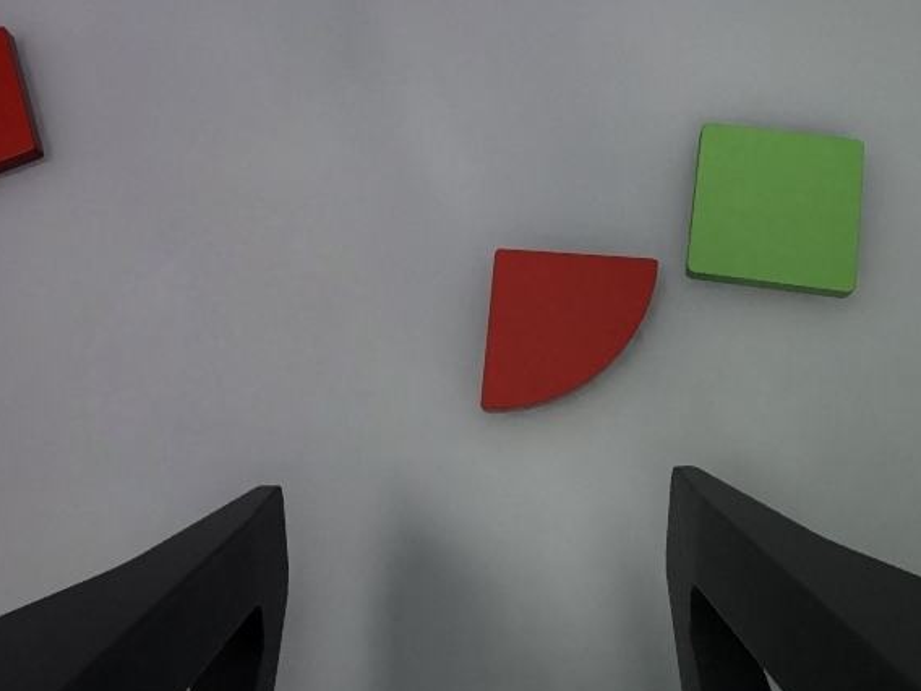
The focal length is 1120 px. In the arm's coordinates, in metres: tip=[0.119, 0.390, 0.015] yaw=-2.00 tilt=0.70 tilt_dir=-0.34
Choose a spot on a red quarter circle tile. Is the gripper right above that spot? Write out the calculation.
Red quarter circle tile: at (544, 338)
Spot straight below the gripper: (494, 542)
Offset right in the picture ~ 0.008 m
Offset up in the picture ~ 0.029 m
Picture right, in the arm's axes = (cos(yaw), sin(yaw)) = (cos(-2.00), sin(-2.00)) = (-0.416, -0.909)
Picture up, in the arm's axes = (-sin(yaw), cos(yaw)) = (0.909, -0.416)
Move = offset right * picture right + offset up * picture up = 0.008 * (-0.416, -0.909) + 0.029 * (0.909, -0.416) = (0.023, -0.019) m
New position = tip + move = (0.119, 0.390) + (0.023, -0.019) = (0.142, 0.371) m
Length of the move = sqrt(0.023**2 + (-0.019)**2) = 0.030 m
Lined up (within 0.02 m)? 0.030 >= 0.02, so no
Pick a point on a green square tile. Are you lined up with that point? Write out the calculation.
Green square tile: at (738, 211)
Spot straight below the gripper: (494, 542)
Offset right in the picture ~ 0.037 m
Offset up in the picture ~ 0.048 m
Picture right, in the arm's axes = (cos(yaw), sin(yaw)) = (cos(-2.00), sin(-2.00)) = (-0.416, -0.909)
Picture up, in the arm's axes = (-sin(yaw), cos(yaw)) = (0.909, -0.416)
Move = offset right * picture right + offset up * picture up = 0.037 * (-0.416, -0.909) + 0.048 * (0.909, -0.416) = (0.028, -0.054) m
New position = tip + move = (0.119, 0.390) + (0.028, -0.054) = (0.147, 0.336) m
Length of the move = sqrt(0.028**2 + (-0.054)**2) = 0.061 m
Lined up (within 0.02 m)? 0.061 >= 0.02, so no
